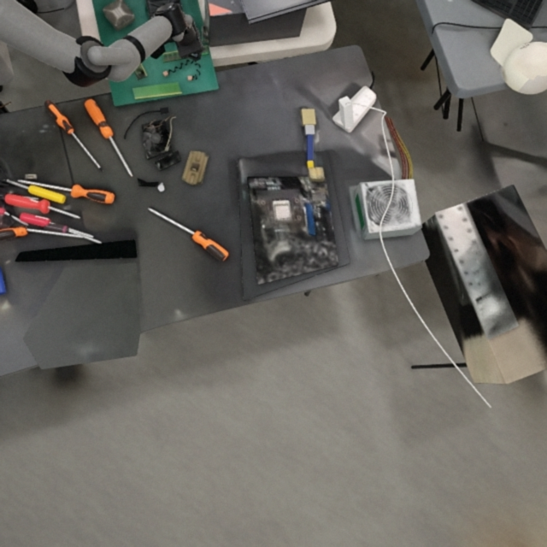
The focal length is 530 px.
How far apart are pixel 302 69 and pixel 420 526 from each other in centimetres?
178.0

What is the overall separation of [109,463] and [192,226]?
110.1cm

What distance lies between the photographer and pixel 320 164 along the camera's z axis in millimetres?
1556

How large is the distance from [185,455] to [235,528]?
34.0cm

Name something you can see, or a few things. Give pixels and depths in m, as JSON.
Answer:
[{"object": "black motherboard", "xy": [297, 202], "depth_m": 1.517}, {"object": "flat black rectangular slab", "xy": [289, 169], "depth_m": 1.542}, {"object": "orange screwdriver", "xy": [91, 109], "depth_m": 1.490}, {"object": "grey power supply", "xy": [401, 220], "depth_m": 1.472}, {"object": "green work mat", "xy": [128, 97], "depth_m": 1.531}, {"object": "black strip", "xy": [61, 253], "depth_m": 1.425}]

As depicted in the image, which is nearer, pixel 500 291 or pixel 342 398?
pixel 500 291

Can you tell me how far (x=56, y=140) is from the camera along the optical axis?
4.902 feet

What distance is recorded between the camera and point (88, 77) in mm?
1073

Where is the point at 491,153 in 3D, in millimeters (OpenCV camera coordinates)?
(1015, -560, 2460)

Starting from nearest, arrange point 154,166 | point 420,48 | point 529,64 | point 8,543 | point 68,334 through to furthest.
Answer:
1. point 68,334
2. point 154,166
3. point 529,64
4. point 8,543
5. point 420,48

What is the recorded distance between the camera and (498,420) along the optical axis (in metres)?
2.224

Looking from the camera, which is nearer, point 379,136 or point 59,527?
point 379,136

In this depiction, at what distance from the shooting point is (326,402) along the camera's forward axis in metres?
2.163

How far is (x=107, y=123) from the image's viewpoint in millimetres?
1519

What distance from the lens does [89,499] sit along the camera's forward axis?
6.565 feet

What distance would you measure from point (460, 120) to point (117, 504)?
1970 millimetres

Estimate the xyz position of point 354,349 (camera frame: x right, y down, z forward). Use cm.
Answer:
(34.0, 31.8, 221.7)

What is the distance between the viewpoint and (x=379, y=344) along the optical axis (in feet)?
7.324
